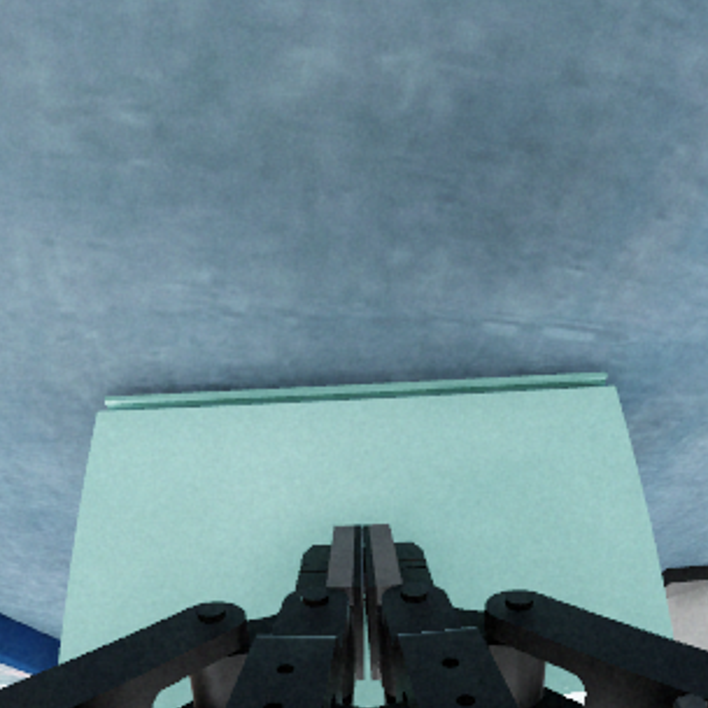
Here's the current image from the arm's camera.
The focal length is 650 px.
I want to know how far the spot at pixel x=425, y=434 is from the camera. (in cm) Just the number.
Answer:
18.5
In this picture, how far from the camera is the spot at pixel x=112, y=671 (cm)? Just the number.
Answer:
8.5
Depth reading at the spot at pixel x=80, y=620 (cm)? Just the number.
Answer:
15.4
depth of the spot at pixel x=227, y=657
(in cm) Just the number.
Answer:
9.9
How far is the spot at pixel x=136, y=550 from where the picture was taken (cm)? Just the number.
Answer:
16.6
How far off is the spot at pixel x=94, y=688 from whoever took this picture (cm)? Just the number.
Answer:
8.0
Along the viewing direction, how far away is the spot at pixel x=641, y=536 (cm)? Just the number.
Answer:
16.2
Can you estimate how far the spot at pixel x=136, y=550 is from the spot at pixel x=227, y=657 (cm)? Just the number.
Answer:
7.7
